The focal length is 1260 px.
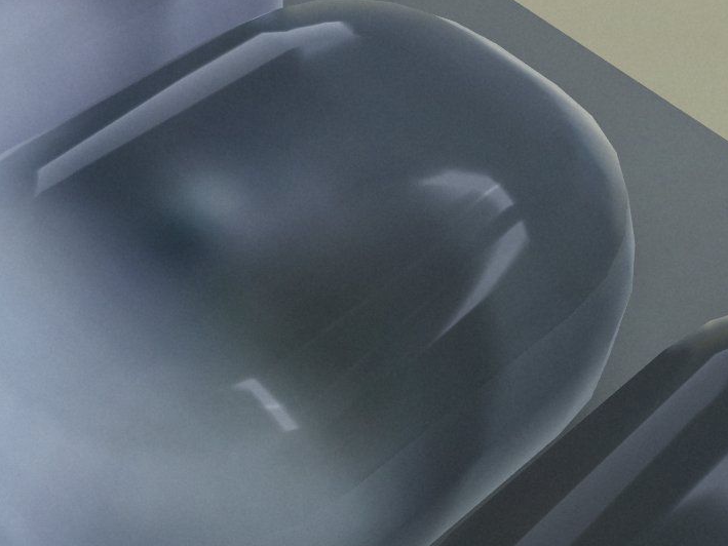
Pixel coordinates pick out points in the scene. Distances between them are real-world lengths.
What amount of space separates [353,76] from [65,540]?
0.270 ft

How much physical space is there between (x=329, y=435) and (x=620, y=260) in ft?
0.184

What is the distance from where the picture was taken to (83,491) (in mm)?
158

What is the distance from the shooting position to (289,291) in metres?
0.170

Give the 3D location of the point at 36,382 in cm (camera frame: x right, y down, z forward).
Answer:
(-4.2, 1.4, 16.3)

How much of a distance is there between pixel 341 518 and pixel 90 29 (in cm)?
10.1

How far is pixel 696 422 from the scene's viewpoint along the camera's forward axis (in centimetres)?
15.8

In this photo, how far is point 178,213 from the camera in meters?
0.179

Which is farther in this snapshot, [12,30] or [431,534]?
[12,30]

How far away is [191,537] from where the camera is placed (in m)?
0.157

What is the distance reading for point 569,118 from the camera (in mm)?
195

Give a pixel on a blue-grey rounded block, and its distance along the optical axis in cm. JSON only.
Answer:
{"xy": [323, 368], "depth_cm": 16.4}

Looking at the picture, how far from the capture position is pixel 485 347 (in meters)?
0.173

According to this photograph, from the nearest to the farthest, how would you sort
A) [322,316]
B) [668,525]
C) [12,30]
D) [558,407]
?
[668,525] < [322,316] < [558,407] < [12,30]

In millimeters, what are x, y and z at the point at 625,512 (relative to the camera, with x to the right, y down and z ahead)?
(31, 29, 149)

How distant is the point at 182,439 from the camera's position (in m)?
0.157

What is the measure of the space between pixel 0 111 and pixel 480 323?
0.302 feet

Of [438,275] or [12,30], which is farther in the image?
[12,30]
